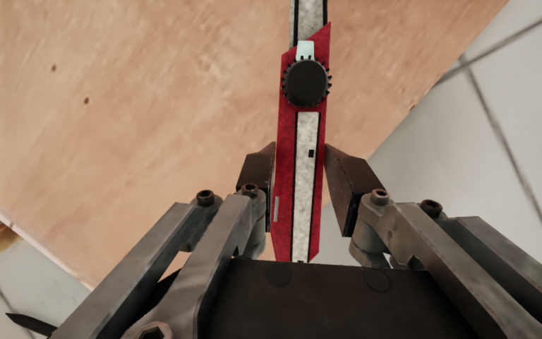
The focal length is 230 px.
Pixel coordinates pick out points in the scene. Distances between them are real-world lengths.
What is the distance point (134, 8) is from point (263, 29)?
4.32 inches

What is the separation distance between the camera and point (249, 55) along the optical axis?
0.628 feet

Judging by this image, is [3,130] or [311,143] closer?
[311,143]

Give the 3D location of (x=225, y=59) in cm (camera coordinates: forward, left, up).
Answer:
(19.3, 3.8, 9.2)

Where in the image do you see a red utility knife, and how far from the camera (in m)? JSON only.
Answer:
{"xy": [312, 68], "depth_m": 0.113}

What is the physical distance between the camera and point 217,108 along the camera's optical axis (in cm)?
19.7

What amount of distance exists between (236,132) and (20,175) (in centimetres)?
20.6

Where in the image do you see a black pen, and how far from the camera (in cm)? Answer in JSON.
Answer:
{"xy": [24, 320], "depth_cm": 22.4}

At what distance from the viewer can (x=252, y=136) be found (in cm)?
19.9

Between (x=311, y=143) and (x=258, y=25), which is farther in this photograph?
(x=258, y=25)

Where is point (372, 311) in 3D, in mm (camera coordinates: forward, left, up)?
(41, -18, -25)

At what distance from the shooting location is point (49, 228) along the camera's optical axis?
21.7cm

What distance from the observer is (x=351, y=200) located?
78 mm

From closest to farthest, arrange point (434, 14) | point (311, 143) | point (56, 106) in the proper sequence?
point (311, 143) → point (434, 14) → point (56, 106)

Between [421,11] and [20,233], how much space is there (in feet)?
1.330

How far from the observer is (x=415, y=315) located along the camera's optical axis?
0.132 feet

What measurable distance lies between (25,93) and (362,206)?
0.954 ft

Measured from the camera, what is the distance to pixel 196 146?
0.202 meters

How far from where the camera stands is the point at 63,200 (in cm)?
21.3
